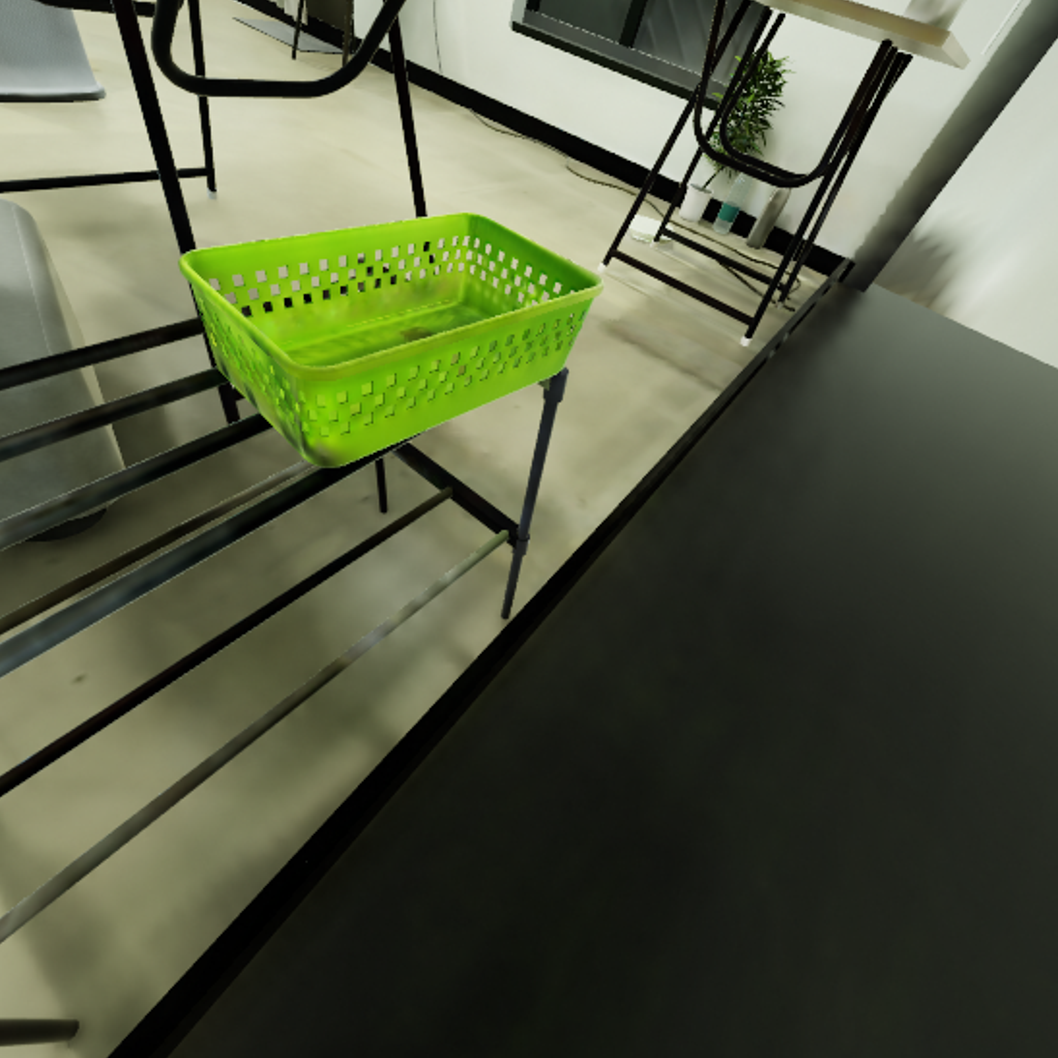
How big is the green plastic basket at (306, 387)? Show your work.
Real span ≈ 27.2 cm
Edges: (216, 365), (587, 313)
Span in the image = √((587 - 216)² + (365 - 313)²) = 375 px
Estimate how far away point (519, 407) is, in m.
1.114
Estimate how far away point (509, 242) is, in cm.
45.3
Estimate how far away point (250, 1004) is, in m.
0.445
